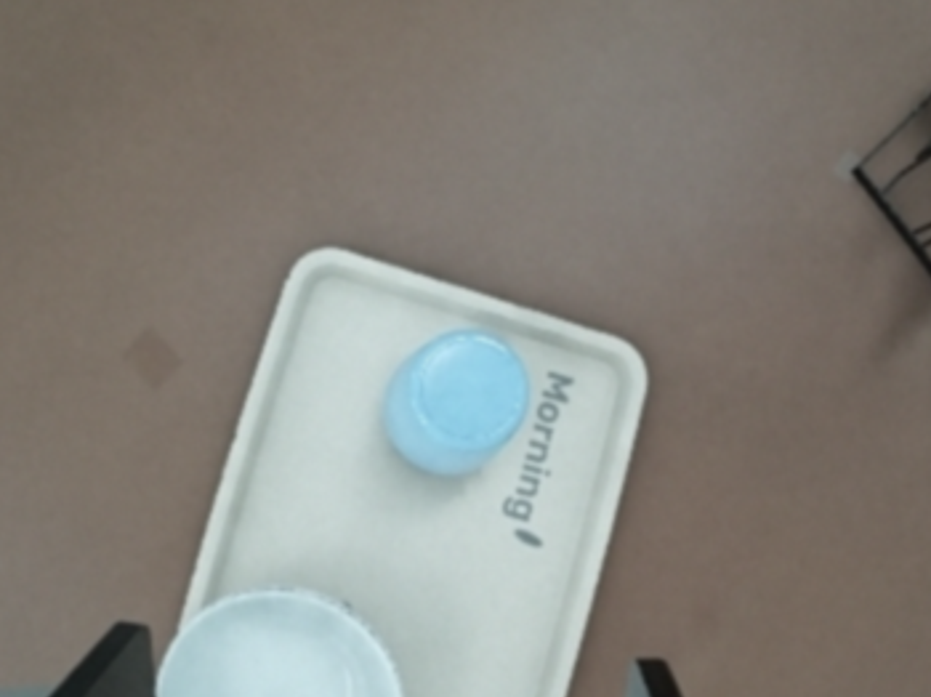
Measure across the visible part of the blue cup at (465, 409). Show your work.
Actual size ≈ 6.3 cm
Edges: (410, 354), (502, 446)
Apparent size = √((502 - 410)² + (446 - 354)²) = 130 px
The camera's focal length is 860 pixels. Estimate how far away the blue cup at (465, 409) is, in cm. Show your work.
Depth = focal length · actual size / apparent size = 860 · 6.3 / 130 = 41.7 cm
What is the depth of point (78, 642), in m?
0.416
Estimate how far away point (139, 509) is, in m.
0.439
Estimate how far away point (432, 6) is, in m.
0.532
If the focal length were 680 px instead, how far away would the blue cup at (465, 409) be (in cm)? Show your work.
Depth = focal length · actual size / apparent size = 680 · 6.3 / 130 = 33.0 cm
